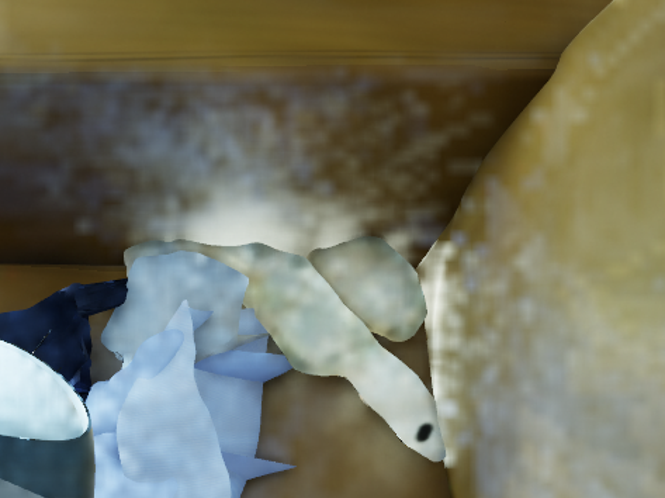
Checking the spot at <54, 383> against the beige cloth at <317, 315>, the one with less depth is the spot at <54, 383>.
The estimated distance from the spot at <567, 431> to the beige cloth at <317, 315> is 27.5 centimetres.
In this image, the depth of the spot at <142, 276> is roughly 71.4 centimetres.
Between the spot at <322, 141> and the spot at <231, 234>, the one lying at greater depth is the spot at <231, 234>.
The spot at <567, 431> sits 52.7 centimetres from the camera.
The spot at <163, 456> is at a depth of 55.5 centimetres.
